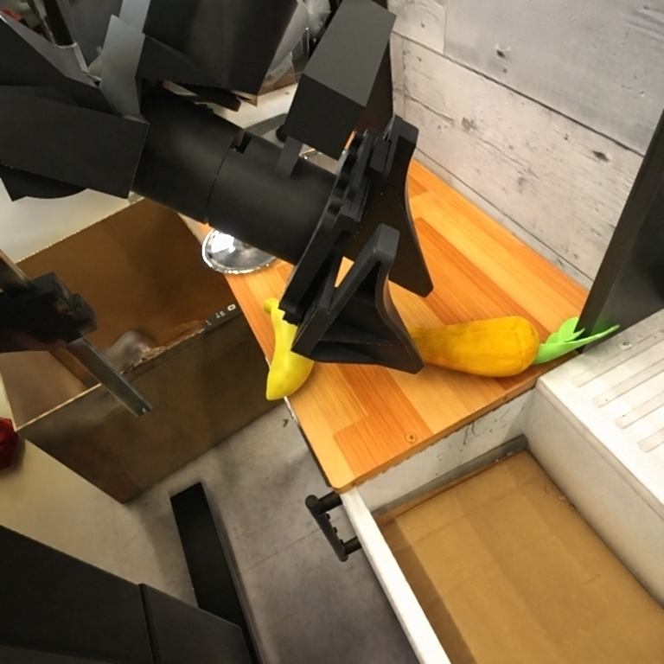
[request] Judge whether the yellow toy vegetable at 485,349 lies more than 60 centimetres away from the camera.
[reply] No.
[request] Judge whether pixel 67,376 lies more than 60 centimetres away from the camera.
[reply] Yes.
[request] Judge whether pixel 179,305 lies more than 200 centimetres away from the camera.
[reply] No.
